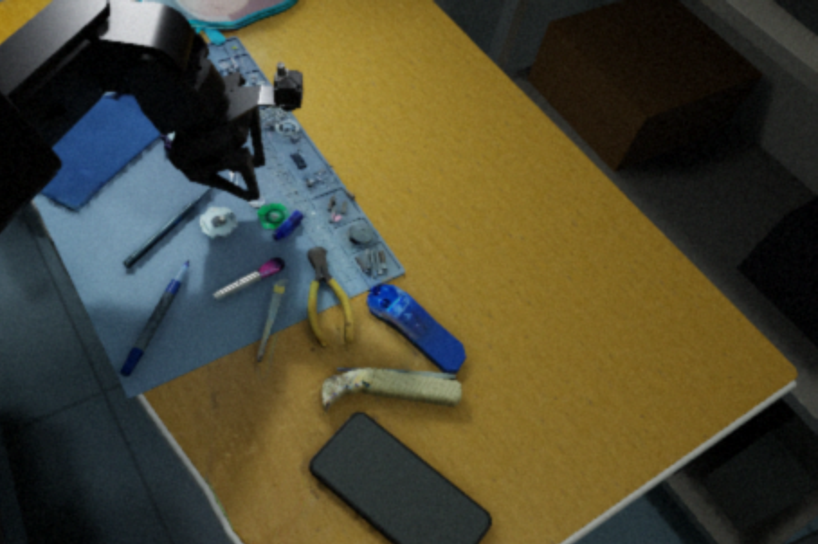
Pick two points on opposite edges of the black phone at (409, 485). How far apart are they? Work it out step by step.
Physical span ≈ 7.8 cm
Edge pixels: (375, 527), (428, 463)
Span in pixels = √((428 − 375)² + (527 − 463)²) = 83 px
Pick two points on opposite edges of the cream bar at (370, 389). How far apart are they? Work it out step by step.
Physical span ≈ 13.5 cm
Edge pixels: (322, 392), (461, 384)
Span in pixels = √((461 − 322)² + (392 − 384)²) = 139 px
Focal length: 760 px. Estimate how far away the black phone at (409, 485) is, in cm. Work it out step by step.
Depth = focal length × physical span / span in pixels = 760 × 7.8 / 83 = 71.4 cm
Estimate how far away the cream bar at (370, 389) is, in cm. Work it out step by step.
Depth = focal length × physical span / span in pixels = 760 × 13.5 / 139 = 73.8 cm
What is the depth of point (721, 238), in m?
1.364
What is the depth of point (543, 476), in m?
0.711
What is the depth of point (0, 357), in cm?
163.4
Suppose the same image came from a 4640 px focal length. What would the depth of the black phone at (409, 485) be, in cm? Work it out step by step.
Depth = focal length × physical span / span in pixels = 4640 × 7.8 / 83 = 436.0 cm
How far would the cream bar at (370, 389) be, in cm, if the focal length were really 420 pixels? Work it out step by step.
Depth = focal length × physical span / span in pixels = 420 × 13.5 / 139 = 40.8 cm
